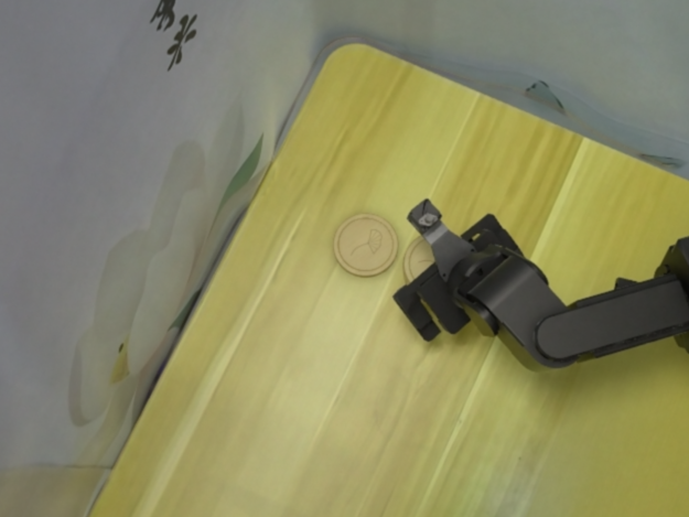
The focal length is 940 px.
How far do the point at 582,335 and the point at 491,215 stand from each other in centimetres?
19.9

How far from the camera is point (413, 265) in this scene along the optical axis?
3.483 feet

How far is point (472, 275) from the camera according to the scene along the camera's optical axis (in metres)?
0.938

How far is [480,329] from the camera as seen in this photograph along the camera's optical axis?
0.936m

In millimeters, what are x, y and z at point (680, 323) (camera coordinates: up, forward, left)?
(-60, 879, -312)

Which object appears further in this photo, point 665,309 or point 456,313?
point 456,313

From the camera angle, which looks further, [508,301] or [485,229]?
[485,229]

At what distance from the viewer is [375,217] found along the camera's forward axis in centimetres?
111.6

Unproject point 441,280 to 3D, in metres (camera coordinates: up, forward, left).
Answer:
(-0.023, 0.983, -0.101)

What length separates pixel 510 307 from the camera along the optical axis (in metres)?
0.889

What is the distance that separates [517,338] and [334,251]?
29.4 centimetres

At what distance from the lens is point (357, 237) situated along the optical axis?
3.645ft

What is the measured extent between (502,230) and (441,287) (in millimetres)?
99

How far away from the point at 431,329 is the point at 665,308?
249 mm

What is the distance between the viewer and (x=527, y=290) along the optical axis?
2.927 feet

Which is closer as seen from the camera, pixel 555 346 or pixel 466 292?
pixel 555 346

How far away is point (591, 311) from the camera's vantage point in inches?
34.58
